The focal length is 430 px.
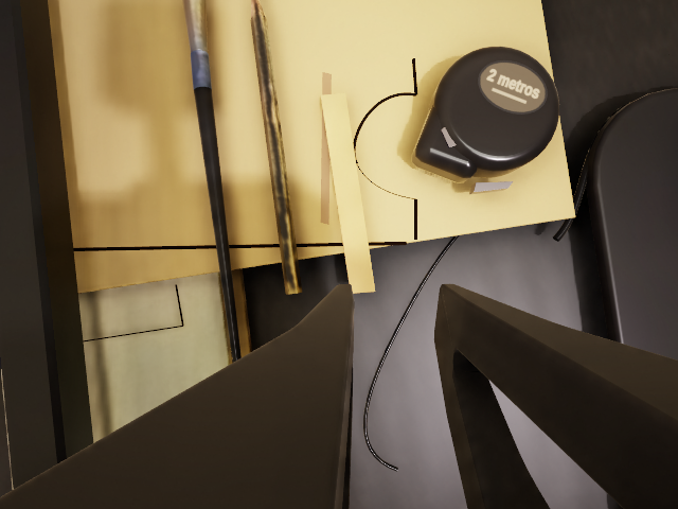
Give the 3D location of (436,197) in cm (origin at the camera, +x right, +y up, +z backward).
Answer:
(4.3, 2.5, -18.8)

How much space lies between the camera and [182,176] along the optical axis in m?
0.189

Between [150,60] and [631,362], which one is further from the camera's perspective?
[150,60]

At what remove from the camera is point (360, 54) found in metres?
0.191

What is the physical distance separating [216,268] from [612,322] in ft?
0.565

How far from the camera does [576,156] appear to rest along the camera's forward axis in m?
0.204

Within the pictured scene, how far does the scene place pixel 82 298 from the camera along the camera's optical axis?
0.625 feet

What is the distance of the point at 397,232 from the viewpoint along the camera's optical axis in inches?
7.40

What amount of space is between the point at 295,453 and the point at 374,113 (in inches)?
7.12

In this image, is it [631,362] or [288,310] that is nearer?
[631,362]

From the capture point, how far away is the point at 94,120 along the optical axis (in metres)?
0.190

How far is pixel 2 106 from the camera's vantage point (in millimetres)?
152

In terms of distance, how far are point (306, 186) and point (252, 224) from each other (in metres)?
0.029

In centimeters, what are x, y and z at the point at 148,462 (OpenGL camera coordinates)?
(-1.1, -1.2, -2.5)

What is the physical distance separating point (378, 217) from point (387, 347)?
60mm

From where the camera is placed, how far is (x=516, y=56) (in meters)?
0.168
